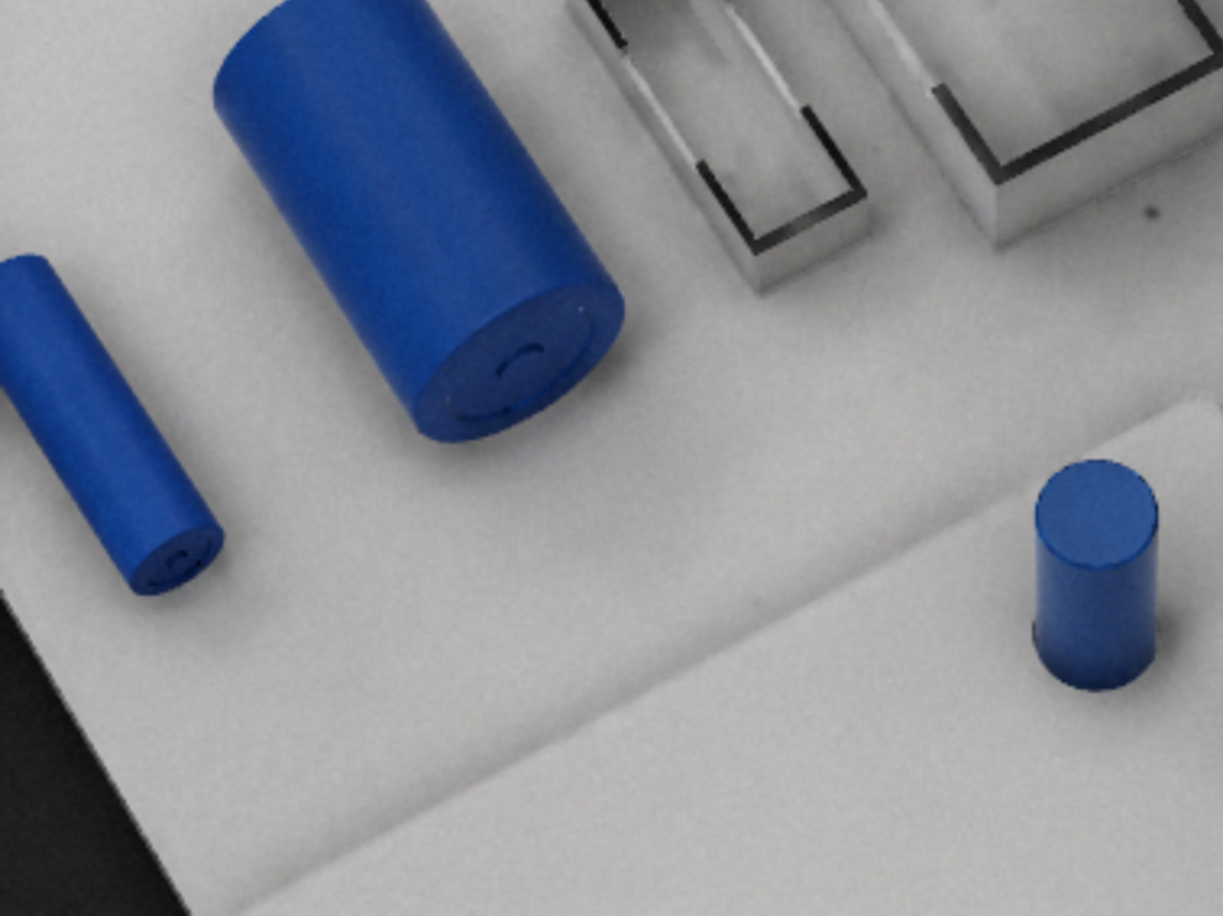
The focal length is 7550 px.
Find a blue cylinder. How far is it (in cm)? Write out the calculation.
Pixel: (1075, 584)
Edges: (1035, 576), (1157, 576)
Size in pixels = 1157 − 1035 = 122 px
Real size ≈ 1.6 cm
Depth = focal length × real size ÷ size in pixels = 7550 × 1.6 ÷ 122 = 99.0 cm
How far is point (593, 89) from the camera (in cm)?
106.4
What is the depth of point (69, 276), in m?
1.050
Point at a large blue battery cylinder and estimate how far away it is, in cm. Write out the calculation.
Pixel: (496, 322)
Edges: (281, 3), (549, 406)
Size in pixels = √((549 − 281)² + (406 − 3)²) = 484 px
Real size ≈ 6.6 cm
Depth = focal length × real size ÷ size in pixels = 7550 × 6.6 ÷ 484 = 103.0 cm
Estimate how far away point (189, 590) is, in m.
1.027
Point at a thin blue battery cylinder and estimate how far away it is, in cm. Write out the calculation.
Pixel: (59, 357)
Edges: (45, 454), (135, 395)
Size in pixels = √((135 − 45)² + (454 − 395)²) = 108 px
Real size ≈ 1.4 cm
Depth = focal length × real size ÷ size in pixels = 7550 × 1.4 ÷ 108 = 97.9 cm
